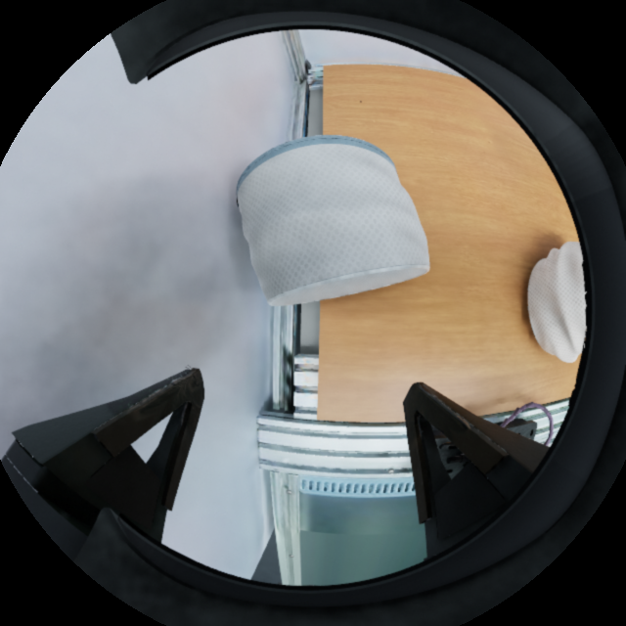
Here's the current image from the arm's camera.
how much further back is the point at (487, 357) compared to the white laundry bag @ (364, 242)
Approx. 4.7 in

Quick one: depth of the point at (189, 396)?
Approx. 3.2 in

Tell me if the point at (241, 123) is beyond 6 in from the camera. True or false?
True

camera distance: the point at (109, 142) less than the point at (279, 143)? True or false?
True

